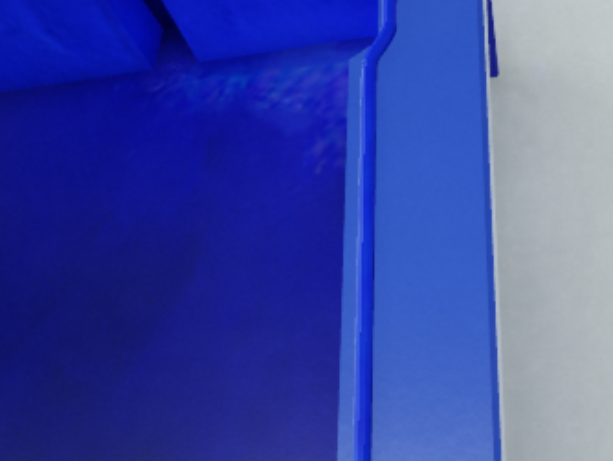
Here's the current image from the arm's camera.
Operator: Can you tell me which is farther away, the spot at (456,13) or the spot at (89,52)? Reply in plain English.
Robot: Probably the spot at (89,52).
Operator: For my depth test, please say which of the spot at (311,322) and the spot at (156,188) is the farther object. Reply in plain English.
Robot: Probably the spot at (156,188).
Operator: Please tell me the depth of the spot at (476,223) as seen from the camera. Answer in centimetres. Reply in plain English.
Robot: About 9 cm from the camera.
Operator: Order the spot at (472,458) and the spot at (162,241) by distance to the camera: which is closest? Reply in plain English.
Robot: The spot at (472,458), I think.
